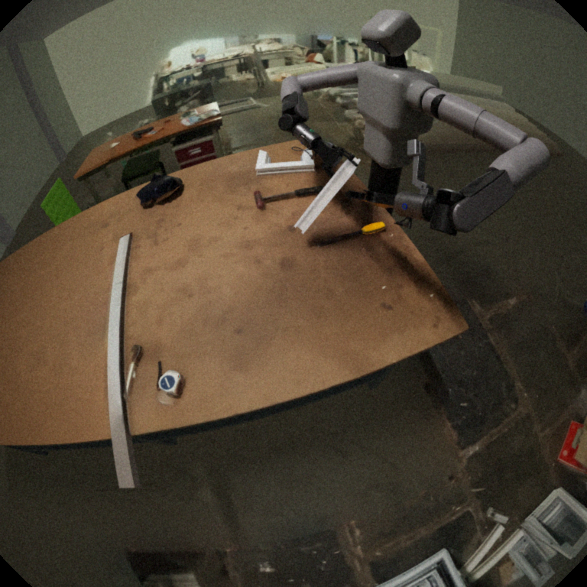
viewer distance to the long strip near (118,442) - 20 in
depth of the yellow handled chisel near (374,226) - 33 in
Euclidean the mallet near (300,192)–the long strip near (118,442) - 39 in
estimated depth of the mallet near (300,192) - 38 in
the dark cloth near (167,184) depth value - 40 in
